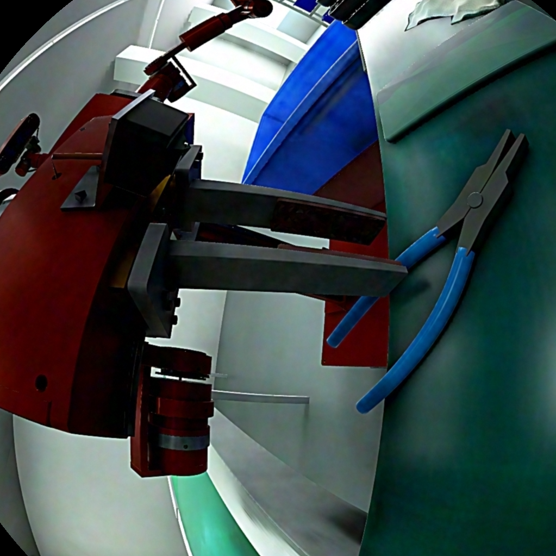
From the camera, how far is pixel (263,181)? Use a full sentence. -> From the look of it, pixel (263,181) is 31.2 inches from the camera.
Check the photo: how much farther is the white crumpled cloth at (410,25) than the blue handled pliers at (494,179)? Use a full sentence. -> Along the optical axis, the white crumpled cloth at (410,25) lies beyond the blue handled pliers at (494,179) by 3.3 inches.
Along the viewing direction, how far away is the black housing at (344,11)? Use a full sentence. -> The distance from the camera to the black housing at (344,11) is 10.1 inches.
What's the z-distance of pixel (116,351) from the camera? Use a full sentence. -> The distance from the camera to pixel (116,351) is 2.8 inches.
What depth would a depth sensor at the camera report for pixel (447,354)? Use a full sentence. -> The range from the camera to pixel (447,354) is 3.7 inches.
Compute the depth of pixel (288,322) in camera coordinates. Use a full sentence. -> Pixel (288,322) lies at roughly 70.7 inches from the camera.
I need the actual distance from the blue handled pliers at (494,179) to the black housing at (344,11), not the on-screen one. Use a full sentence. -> Taking depth into account, the blue handled pliers at (494,179) and the black housing at (344,11) are 17.1 inches apart.
